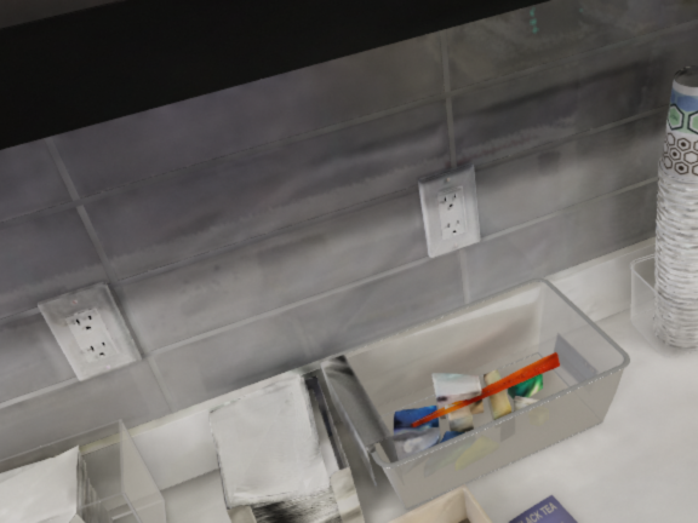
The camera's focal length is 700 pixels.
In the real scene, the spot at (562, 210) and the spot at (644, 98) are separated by one hundred seventy-two millimetres, point to point.
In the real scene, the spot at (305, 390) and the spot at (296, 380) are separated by seventeen millimetres, point to point.
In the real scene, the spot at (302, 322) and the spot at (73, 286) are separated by two hundred sixty-eight millimetres, point to point.
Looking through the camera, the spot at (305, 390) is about eight hundred sixty-one millimetres away.
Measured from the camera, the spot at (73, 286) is seven hundred sixty-one millimetres away.
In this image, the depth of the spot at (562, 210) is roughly nine hundred twenty-five millimetres.
